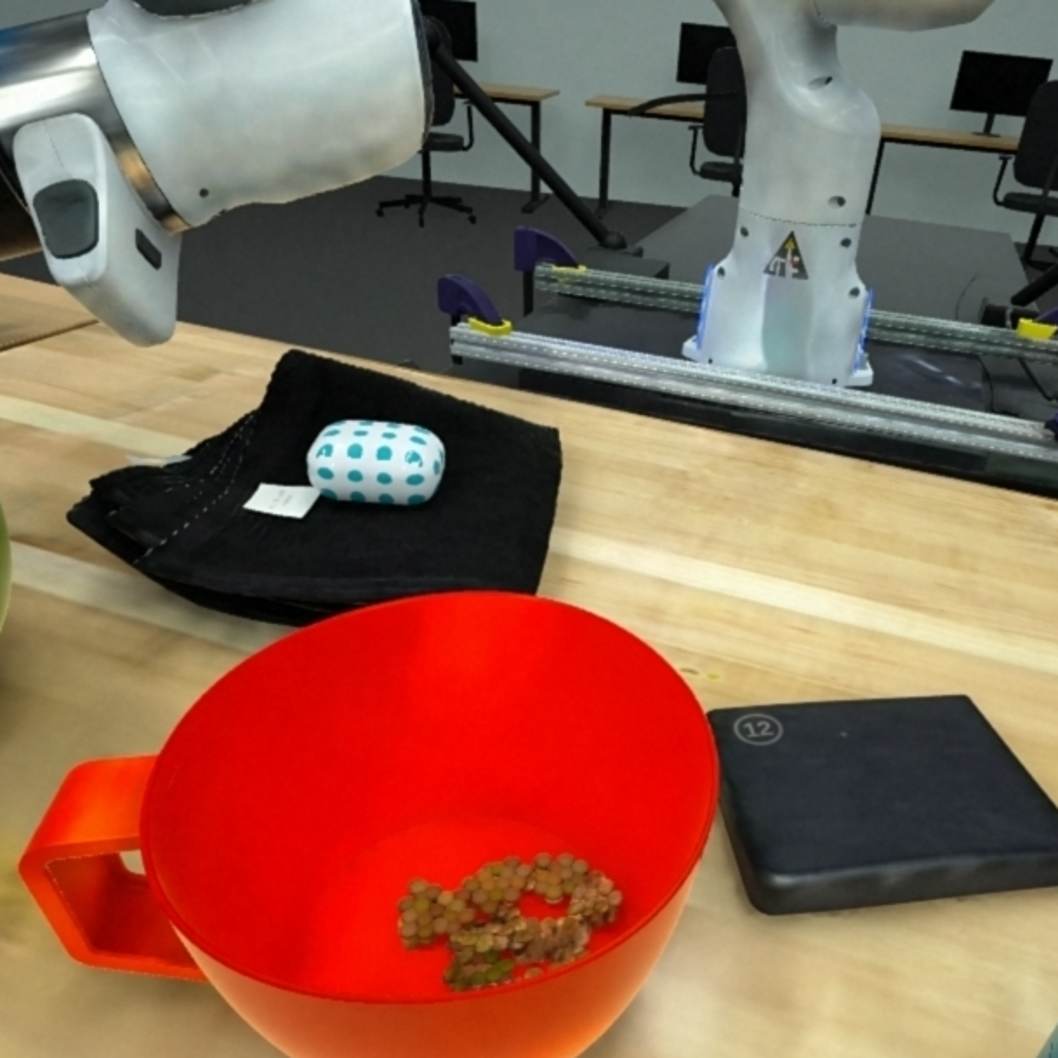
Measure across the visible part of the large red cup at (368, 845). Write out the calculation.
Physical size: about 13.8 cm
Edge pixels: (276, 1045), (487, 592)
Apparent size = sqrt((487 - 276)^2 + (1045 - 592)^2) = 500 px
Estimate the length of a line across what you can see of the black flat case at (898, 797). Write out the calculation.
Physical size: about 12.1 cm
Edge pixels: (721, 814), (1040, 785)
Apparent size = sqrt((1040 - 721)^2 + (814 - 785)^2) = 320 px
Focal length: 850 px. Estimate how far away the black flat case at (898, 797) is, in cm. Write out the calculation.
Distance from the camera = focal length * physical size / apparent size = 850 * 12.1 / 320 = 32.1 cm
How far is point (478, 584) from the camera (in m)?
0.359
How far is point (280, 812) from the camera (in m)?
0.257
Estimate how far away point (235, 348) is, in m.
0.671
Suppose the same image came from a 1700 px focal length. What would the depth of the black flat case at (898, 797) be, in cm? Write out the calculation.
Distance from the camera = focal length * physical size / apparent size = 1700 * 12.1 / 320 = 64.3 cm
